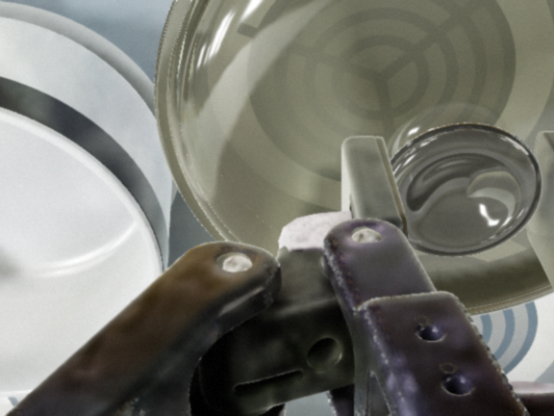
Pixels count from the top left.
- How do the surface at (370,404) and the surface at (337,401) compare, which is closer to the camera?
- the surface at (370,404)
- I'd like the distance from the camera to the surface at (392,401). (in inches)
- 3.5 inches
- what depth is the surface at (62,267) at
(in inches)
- 13.9 inches
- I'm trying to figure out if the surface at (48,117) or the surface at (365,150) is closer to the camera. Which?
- the surface at (365,150)
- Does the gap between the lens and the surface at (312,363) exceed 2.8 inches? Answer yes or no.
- yes
